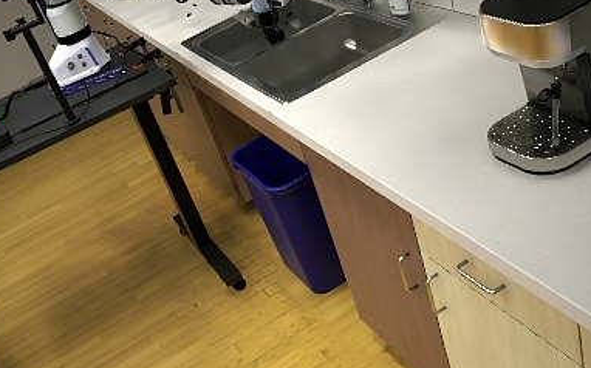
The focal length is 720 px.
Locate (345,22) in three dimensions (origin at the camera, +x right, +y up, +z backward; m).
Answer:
(0.163, 0.529, -2.383)

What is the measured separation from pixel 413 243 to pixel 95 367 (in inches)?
59.56

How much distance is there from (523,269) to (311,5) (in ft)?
5.320

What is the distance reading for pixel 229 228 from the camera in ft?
10.176

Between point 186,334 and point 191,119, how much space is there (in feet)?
3.076

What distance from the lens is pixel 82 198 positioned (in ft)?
12.214

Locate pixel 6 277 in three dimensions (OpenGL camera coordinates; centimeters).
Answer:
(-135.5, -43.9, -330.0)

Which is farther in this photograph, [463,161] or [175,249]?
[175,249]

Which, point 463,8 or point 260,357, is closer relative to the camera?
point 463,8

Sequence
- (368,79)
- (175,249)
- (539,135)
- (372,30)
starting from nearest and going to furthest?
(539,135) < (368,79) < (372,30) < (175,249)

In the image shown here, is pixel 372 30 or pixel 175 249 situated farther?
pixel 175 249

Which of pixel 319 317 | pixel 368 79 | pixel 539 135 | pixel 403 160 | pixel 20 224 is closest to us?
pixel 539 135

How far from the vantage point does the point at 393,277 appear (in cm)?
183.7

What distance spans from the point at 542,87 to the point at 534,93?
0.036m

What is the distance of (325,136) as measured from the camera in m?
1.735

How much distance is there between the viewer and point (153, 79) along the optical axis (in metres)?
2.316

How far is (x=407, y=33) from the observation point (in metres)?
2.070

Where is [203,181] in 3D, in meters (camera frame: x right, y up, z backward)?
(-0.450, 0.011, -3.497)

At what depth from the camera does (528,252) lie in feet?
4.004

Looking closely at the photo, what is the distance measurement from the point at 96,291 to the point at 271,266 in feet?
2.580

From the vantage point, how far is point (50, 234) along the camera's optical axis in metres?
3.516

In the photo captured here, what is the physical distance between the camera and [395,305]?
193.5cm

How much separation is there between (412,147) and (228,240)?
1572 millimetres
